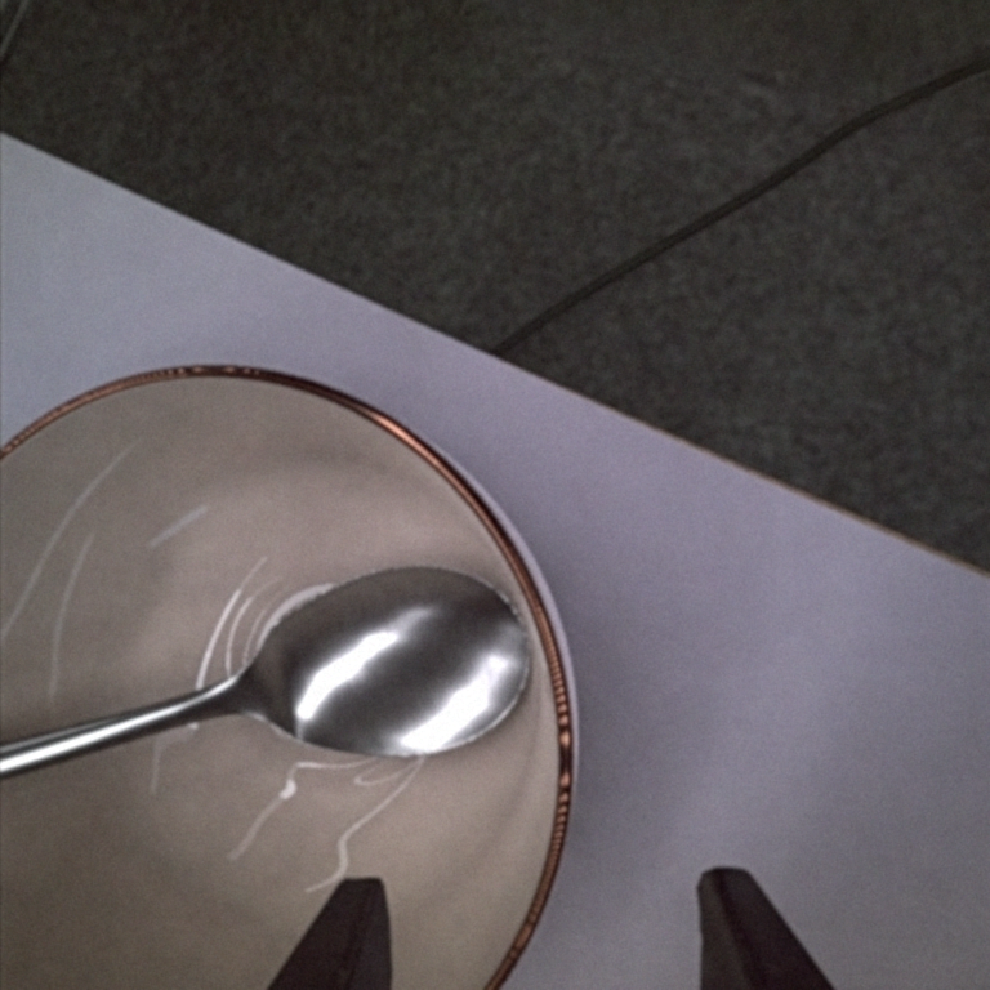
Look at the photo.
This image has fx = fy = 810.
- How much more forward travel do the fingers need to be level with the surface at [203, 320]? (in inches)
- 5 in
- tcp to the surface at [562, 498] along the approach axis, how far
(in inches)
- 4 in
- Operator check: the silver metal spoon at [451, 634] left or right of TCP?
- left
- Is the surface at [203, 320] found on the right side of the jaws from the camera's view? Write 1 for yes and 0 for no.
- 0
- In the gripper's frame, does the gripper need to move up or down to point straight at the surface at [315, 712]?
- down
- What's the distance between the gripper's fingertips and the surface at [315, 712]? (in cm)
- 7 cm
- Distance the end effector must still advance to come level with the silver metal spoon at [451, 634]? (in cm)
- 6 cm
